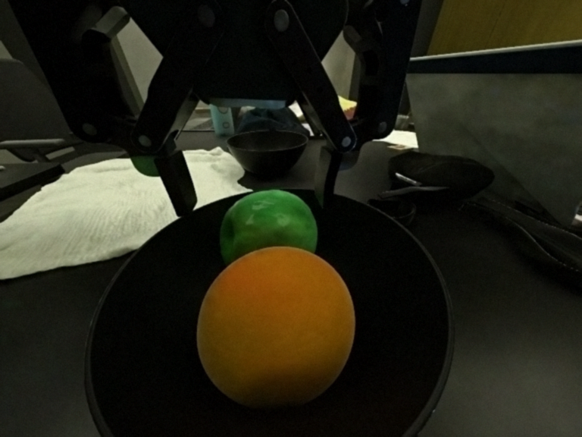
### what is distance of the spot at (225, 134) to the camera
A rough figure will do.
about 67 cm

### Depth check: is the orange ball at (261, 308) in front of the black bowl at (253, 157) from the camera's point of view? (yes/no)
yes

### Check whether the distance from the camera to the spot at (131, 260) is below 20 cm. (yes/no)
yes

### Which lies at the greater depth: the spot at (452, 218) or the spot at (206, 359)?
the spot at (452, 218)

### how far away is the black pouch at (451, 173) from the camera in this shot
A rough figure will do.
about 29 cm

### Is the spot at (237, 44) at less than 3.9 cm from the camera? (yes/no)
no

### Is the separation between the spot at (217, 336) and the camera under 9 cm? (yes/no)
yes

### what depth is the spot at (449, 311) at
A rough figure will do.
about 7 cm

